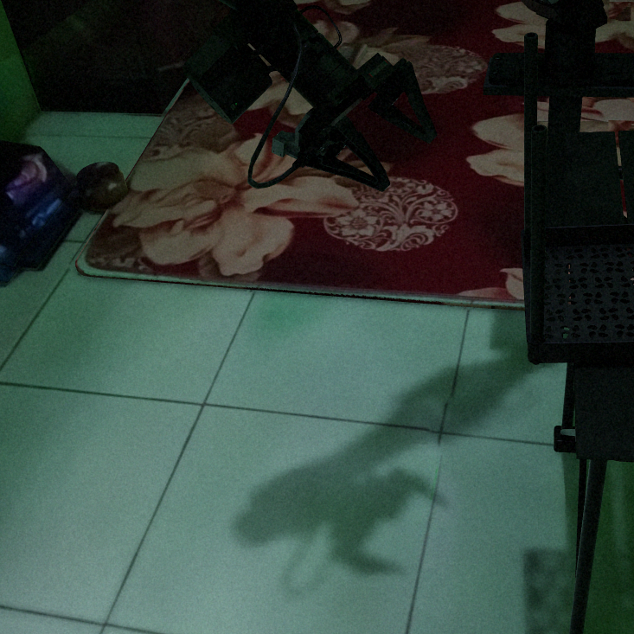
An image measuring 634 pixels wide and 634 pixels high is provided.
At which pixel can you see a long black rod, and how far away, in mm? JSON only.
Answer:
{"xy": [537, 278], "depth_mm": 773}

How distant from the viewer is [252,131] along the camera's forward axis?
85.11 inches

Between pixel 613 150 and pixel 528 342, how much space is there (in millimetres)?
366

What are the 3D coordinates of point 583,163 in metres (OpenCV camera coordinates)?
(0.308, -0.177, 1.058)

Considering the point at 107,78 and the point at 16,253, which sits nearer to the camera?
the point at 16,253

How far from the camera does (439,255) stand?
173.7cm

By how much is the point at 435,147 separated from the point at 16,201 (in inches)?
35.34

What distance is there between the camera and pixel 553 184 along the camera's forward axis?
4.235ft

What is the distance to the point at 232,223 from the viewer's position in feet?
6.222

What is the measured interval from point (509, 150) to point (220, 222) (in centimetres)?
63.9

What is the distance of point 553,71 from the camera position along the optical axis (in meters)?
1.166

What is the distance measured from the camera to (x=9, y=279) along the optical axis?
186.7cm

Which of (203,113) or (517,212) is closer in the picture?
(517,212)

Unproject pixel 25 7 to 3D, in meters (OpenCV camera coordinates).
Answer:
(-0.696, -0.740, 2.198)

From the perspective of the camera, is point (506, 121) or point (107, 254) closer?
point (107, 254)

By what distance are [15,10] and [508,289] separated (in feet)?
4.565

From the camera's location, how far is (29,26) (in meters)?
2.232

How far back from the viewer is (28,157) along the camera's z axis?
1959 millimetres
